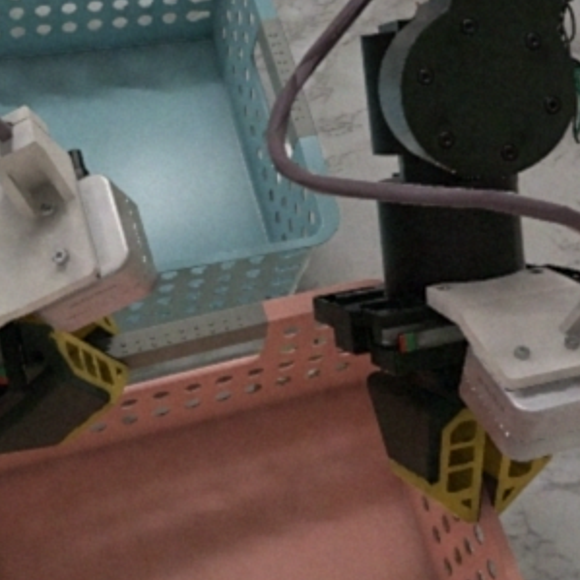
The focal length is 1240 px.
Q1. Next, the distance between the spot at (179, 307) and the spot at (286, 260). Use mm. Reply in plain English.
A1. The spot at (286, 260) lies at a distance from the spot at (179, 307) of about 64 mm.

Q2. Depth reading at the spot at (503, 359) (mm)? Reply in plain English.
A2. The range from the camera to the spot at (503, 359) is 417 mm.

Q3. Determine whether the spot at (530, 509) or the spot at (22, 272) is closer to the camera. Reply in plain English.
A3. Measured from the camera, the closer of the spot at (530, 509) and the spot at (22, 272) is the spot at (22, 272).

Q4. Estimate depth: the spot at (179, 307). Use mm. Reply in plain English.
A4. The spot at (179, 307) appears at a camera distance of 653 mm.

